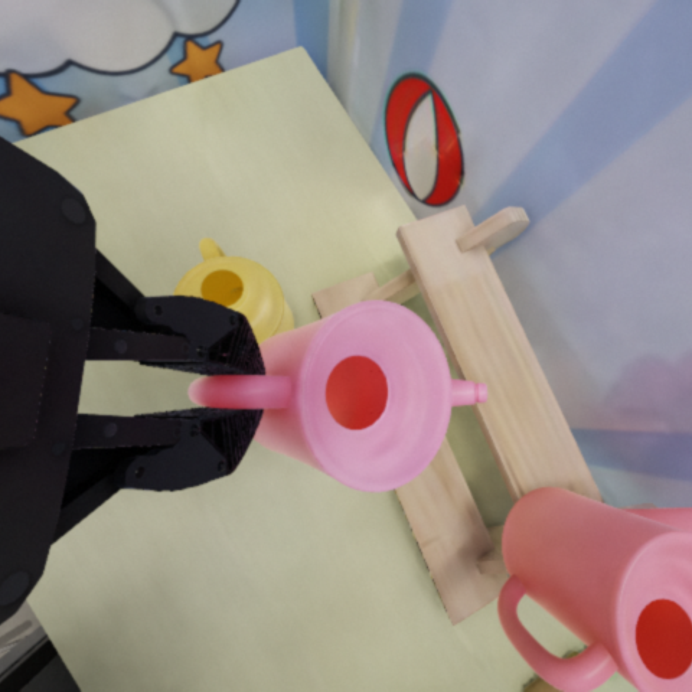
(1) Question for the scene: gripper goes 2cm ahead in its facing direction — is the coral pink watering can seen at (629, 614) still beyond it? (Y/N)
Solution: Y
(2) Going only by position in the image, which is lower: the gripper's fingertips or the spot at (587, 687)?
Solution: the spot at (587, 687)
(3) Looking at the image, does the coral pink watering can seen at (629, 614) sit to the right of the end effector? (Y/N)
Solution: Y
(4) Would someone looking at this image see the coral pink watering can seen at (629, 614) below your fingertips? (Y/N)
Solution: Y
